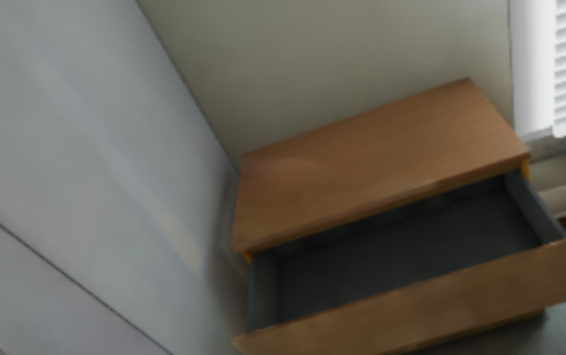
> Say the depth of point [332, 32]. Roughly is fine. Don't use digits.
five feet
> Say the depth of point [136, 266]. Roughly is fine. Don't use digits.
three feet
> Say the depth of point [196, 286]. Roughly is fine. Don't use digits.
four feet
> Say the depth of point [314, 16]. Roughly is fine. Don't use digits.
five feet
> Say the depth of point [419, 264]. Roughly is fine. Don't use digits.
four feet
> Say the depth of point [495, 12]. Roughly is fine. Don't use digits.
four feet
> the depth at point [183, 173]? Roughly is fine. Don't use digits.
four feet
